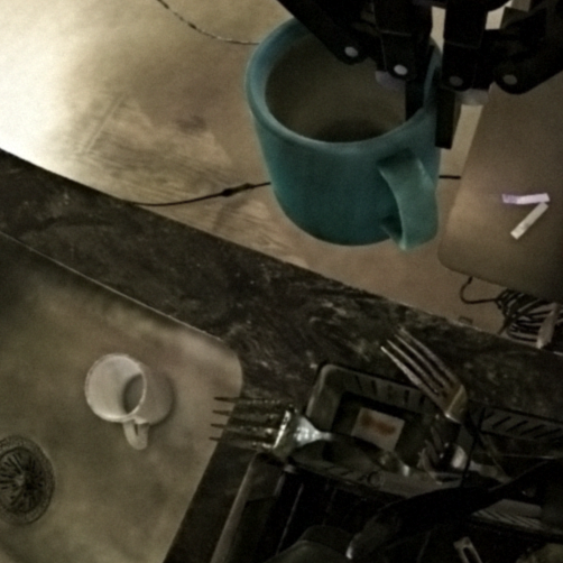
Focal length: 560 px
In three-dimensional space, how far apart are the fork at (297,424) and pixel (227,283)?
9.2 inches.
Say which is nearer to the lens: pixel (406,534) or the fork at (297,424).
Pixel (406,534).
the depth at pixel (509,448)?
12.8 inches.
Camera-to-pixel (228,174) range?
61.4 inches.
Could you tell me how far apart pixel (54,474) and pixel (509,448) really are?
21.2 inches.
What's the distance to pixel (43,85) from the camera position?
72.7 inches.
